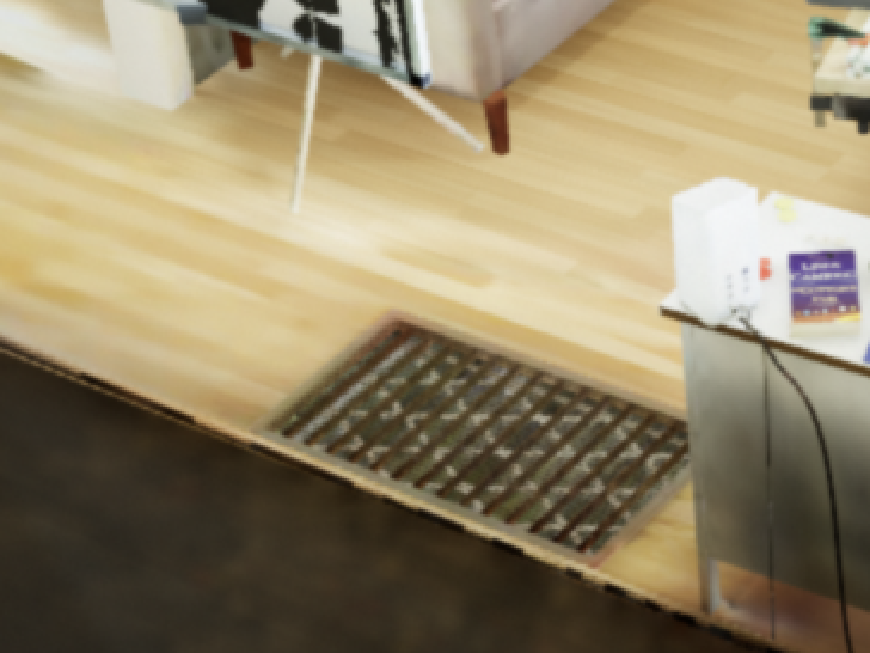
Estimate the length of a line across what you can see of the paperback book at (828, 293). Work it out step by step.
Real size: about 10.7 cm
Edge pixels: (786, 296), (857, 292)
Apparent size = sqrt((857 - 786)^2 + (296 - 292)^2) = 71 px
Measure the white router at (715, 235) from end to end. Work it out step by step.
Real size: about 21.7 cm
Edge pixels: (713, 179), (719, 322)
Apparent size = sqrt((719 - 713)^2 + (322 - 179)^2) = 143 px
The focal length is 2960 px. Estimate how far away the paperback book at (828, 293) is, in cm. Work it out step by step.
Distance from the camera = focal length * real size / apparent size = 2960 * 10.7 / 71 = 446.1 cm
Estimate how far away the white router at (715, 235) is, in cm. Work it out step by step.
Distance from the camera = focal length * real size / apparent size = 2960 * 21.7 / 143 = 449.2 cm
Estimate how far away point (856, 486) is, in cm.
458.3
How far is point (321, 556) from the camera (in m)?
5.20
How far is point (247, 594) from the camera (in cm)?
514.3
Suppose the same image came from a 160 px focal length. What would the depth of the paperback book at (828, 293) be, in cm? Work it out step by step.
Distance from the camera = focal length * real size / apparent size = 160 * 10.7 / 71 = 24.1 cm
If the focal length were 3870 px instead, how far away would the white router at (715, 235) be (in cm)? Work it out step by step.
Distance from the camera = focal length * real size / apparent size = 3870 * 21.7 / 143 = 587.3 cm
